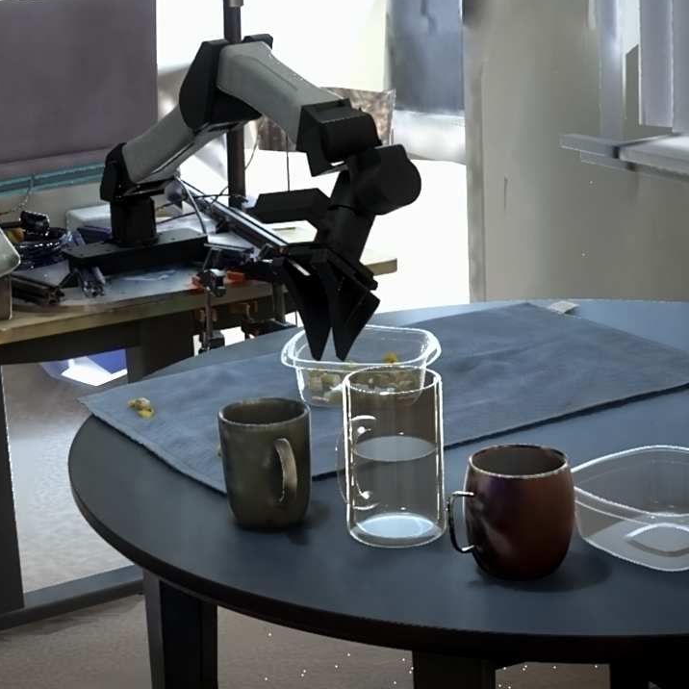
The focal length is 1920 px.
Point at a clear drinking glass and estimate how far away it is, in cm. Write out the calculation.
Pixel: (379, 501)
Edge pixels: (386, 365), (392, 547)
Size in pixels = sqrt((392 - 386)**2 + (547 - 365)**2) = 182 px
Physical size ~ 17.1 cm
Depth = focal length * physical size / size in pixels = 1920 * 17.1 / 182 = 180.4 cm
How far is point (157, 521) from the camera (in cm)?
185.7
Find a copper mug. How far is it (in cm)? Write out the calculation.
Pixel: (529, 489)
Edge pixels: (511, 444), (511, 580)
Size in pixels = 580 - 444 = 136 px
Physical size ~ 12.5 cm
Depth = focal length * physical size / size in pixels = 1920 * 12.5 / 136 = 176.5 cm
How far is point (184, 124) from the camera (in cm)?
241.5
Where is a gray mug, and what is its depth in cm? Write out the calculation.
Pixel: (257, 446)
Edge pixels: (263, 397), (266, 528)
Size in pixels = sqrt((266 - 263)**2 + (528 - 397)**2) = 131 px
Physical size ~ 13.1 cm
Depth = focal length * physical size / size in pixels = 1920 * 13.1 / 131 = 192.0 cm
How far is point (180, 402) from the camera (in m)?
2.19
